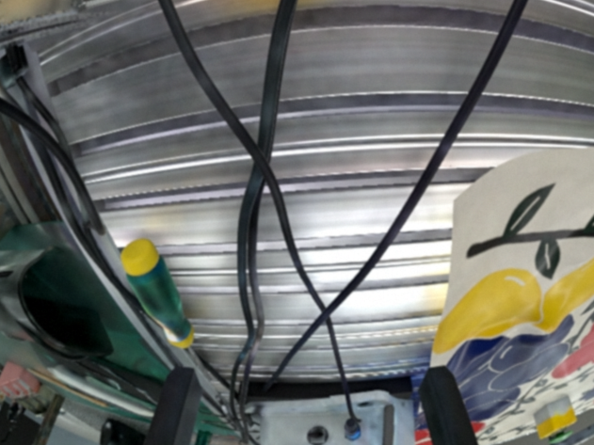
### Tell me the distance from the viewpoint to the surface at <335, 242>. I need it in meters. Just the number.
0.189

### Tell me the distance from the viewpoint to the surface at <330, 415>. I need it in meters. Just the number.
0.288

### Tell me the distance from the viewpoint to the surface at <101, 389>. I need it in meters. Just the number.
0.471

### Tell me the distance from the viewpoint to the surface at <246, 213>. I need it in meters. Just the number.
0.150

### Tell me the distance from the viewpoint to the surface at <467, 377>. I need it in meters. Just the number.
0.294

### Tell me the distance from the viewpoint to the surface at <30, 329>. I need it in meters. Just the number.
0.188

